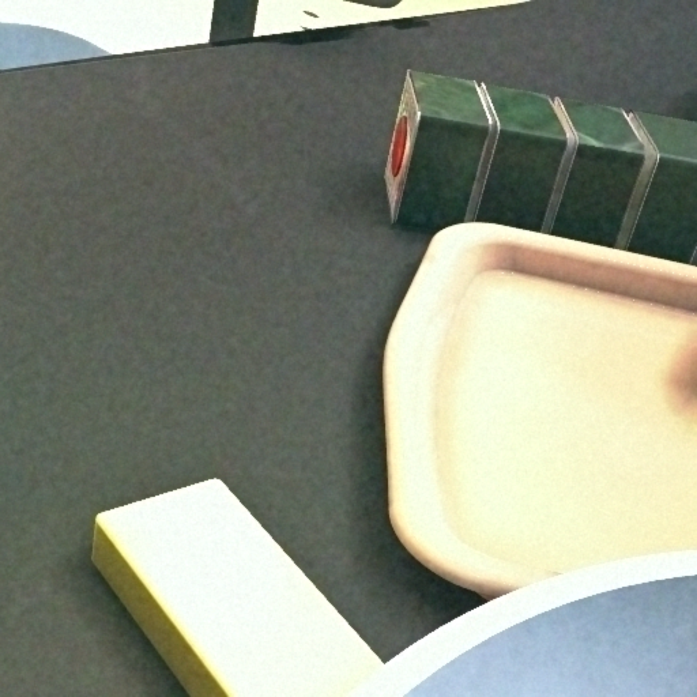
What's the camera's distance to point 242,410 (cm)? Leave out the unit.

25.5

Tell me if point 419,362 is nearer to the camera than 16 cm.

No.

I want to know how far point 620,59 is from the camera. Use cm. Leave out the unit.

54.1

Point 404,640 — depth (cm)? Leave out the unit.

20.6

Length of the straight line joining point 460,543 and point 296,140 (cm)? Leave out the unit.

20.7

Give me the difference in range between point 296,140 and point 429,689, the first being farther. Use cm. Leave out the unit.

25.6

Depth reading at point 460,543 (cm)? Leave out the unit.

21.1

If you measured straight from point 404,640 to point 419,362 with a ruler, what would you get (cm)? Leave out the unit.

7.6

